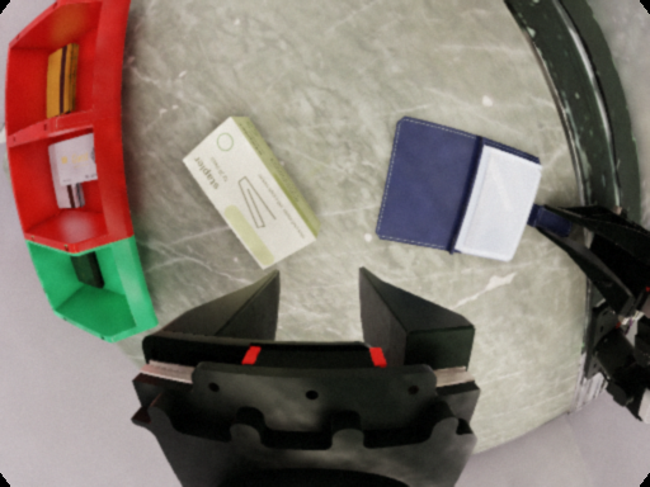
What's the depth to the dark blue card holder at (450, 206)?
About 21.7 centimeters.
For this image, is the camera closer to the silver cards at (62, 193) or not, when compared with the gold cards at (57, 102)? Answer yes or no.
No.
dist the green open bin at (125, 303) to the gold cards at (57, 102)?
About 27.8 centimeters.
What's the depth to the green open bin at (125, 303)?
About 29.3 centimeters.
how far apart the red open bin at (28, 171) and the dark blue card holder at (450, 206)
About 47.7 centimeters.
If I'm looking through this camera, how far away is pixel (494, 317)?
About 26.6 centimeters.
